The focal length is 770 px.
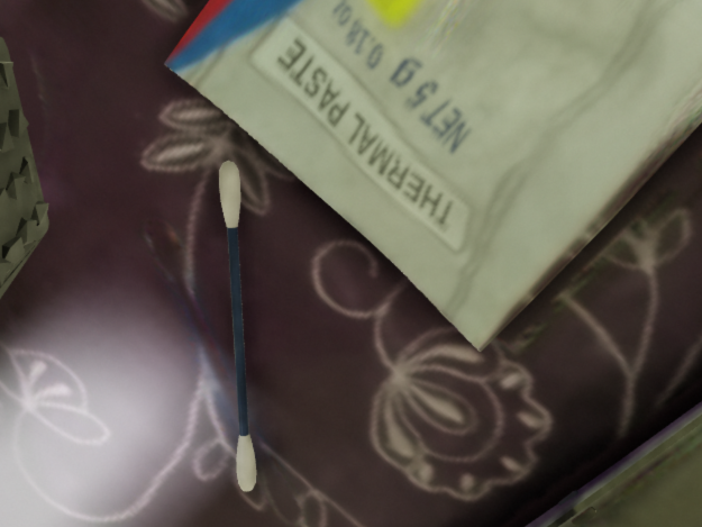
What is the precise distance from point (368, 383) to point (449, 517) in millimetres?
39

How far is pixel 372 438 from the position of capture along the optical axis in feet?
0.61

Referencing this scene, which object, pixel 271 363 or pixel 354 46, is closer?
pixel 354 46

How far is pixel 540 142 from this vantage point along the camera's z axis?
0.15 metres

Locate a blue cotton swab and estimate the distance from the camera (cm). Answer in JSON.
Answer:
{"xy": [229, 200], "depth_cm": 17.1}

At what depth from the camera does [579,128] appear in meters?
0.15

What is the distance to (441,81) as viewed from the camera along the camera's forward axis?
154 mm

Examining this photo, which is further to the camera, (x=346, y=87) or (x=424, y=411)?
(x=424, y=411)

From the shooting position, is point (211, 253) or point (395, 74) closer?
point (395, 74)

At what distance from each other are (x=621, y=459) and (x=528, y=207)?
0.07 meters

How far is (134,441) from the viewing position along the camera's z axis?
0.19 meters

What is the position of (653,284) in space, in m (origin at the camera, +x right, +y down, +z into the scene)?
(0.066, 0.005, 0.169)

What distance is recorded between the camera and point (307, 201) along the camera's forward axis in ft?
0.58

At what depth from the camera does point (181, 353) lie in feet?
0.61

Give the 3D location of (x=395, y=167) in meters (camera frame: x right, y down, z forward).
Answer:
(0.009, -0.020, 0.159)

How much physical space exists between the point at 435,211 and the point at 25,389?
11.2 centimetres

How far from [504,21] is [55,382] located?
13.5cm

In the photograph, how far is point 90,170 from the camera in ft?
0.58
